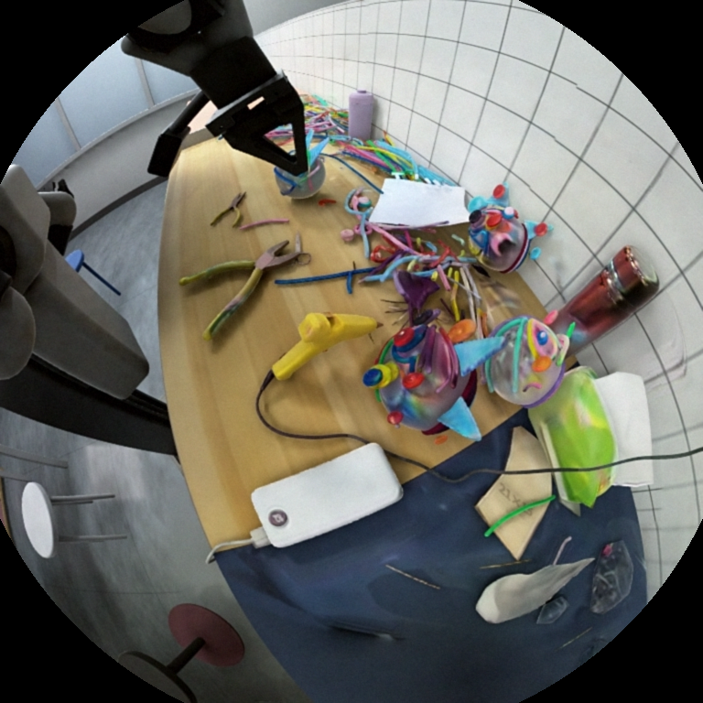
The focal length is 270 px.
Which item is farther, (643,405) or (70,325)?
(70,325)

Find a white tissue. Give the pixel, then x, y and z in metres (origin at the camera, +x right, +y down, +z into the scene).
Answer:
(628, 427), at (0.344, 0.094, 0.195)

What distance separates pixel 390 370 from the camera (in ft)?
0.74

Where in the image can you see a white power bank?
(276,502)

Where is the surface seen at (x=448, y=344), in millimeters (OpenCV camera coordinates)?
(86, -6, 226)

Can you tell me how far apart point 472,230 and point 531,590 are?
1.605 feet

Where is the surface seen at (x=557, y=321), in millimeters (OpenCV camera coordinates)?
(296, -43, 304)

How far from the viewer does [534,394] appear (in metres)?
0.24

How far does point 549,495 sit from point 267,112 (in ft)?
1.69

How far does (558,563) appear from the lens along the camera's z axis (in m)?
0.21

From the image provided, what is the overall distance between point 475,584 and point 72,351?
0.60 metres

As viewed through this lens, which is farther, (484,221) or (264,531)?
(484,221)

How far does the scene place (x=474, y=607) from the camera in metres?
0.20

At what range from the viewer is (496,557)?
9.05 inches

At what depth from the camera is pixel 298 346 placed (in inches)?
11.33

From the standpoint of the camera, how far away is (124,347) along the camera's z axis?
12.24 inches

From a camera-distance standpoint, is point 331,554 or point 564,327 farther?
point 564,327

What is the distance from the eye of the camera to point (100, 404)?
12.96 inches

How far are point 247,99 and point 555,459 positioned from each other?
46.8 cm
